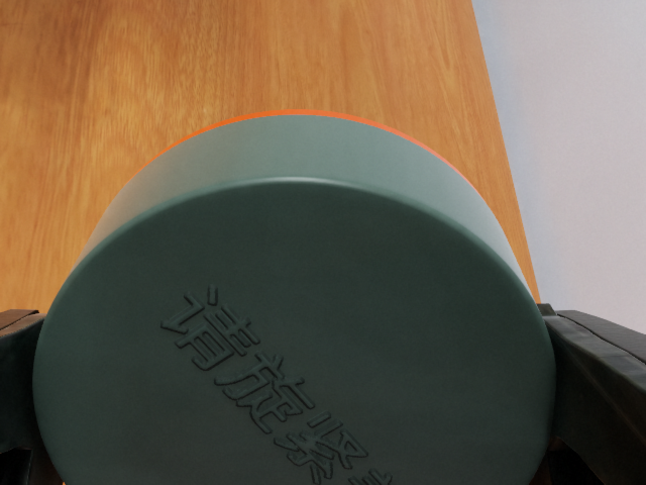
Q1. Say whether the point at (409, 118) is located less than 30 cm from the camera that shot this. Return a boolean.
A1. False

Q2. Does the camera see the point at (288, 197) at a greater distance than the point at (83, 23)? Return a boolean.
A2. False

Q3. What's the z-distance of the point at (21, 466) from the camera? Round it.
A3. About 7 cm.

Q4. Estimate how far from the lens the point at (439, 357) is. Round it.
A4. About 7 cm.

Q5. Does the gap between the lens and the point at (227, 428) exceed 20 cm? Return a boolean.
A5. False

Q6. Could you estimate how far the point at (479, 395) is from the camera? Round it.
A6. About 7 cm.

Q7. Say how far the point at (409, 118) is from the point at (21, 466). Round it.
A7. About 52 cm.

